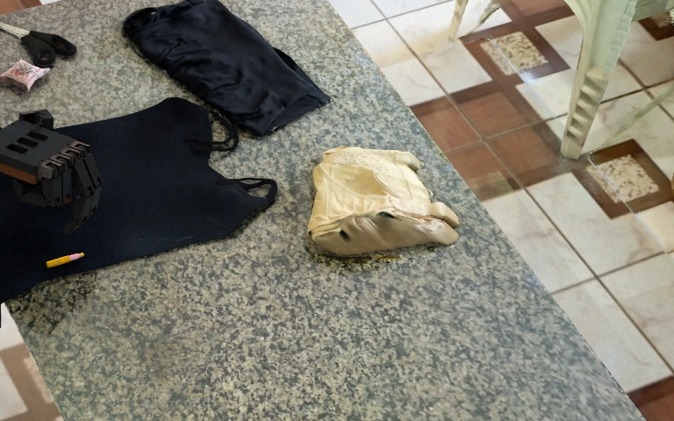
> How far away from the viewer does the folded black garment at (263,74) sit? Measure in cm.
The distance between the lens and the folded black garment at (263,74) is 349 cm.
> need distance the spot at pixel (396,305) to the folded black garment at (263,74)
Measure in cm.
Taking depth into account, the spot at pixel (396,305) and the folded black garment at (263,74) are 58 cm apart.
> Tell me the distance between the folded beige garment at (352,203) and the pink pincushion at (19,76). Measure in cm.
Measured point to point, the folded beige garment at (352,203) and the pink pincushion at (19,76) are 67 cm apart.
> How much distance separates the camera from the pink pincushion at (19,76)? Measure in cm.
The range from the camera to the pink pincushion at (19,76) is 342 cm.
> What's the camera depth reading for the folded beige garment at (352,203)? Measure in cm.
The distance from the camera to the folded beige garment at (352,203) comes out to 327 cm.
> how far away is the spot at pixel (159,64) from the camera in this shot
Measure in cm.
From the lens, the spot at pixel (159,64) is about 350 cm away.
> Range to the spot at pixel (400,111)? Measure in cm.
The distance between the lens and the spot at pixel (400,111) is 350 cm.
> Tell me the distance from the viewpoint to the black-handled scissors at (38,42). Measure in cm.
The distance from the camera to the black-handled scissors at (38,42) is 350 cm.
